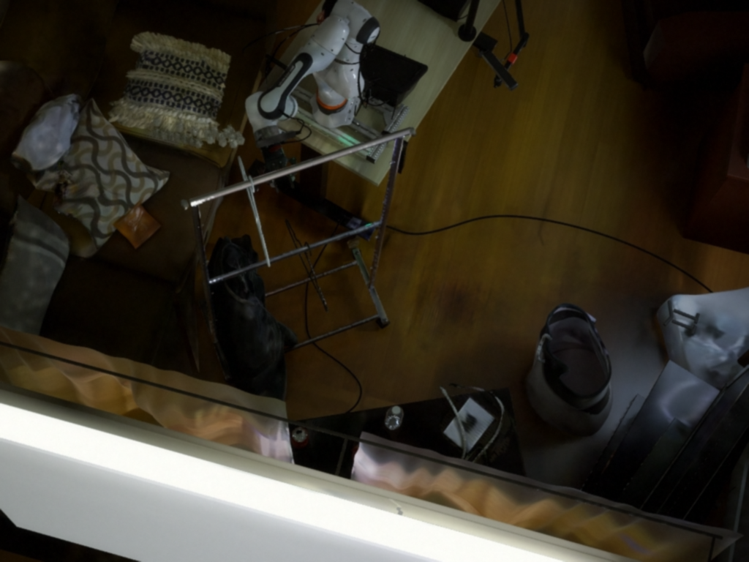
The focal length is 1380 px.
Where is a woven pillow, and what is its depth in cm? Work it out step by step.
Pixel: (183, 64)
Edges: (171, 141), (197, 42)
Size in the image = √((197 - 171)² + (141 - 42)²) = 102 px
Physical size ≈ 44.3 cm
Depth = focal length × physical size / size in the image = 1380 × 44.3 / 102 = 599.4 cm
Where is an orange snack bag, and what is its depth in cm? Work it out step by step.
Pixel: (137, 222)
Edges: (125, 213), (149, 237)
Size in the image = √((149 - 125)² + (237 - 213)²) = 34 px
Physical size ≈ 13.6 cm
Depth = focal length × physical size / size in the image = 1380 × 13.6 / 34 = 552.0 cm
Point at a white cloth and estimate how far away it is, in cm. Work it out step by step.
Pixel: (46, 145)
Edges: (30, 120), (70, 146)
Size in the image = √((70 - 30)² + (146 - 120)²) = 48 px
Physical size ≈ 18.1 cm
Depth = focal length × physical size / size in the image = 1380 × 18.1 / 48 = 520.4 cm
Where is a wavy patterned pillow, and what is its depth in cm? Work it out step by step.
Pixel: (91, 175)
Edges: (58, 212), (125, 142)
Size in the image = √((125 - 58)² + (212 - 142)²) = 97 px
Physical size ≈ 38.5 cm
Depth = focal length × physical size / size in the image = 1380 × 38.5 / 97 = 547.7 cm
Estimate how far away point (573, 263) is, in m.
6.127
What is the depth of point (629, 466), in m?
5.287
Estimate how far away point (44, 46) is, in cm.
538.3
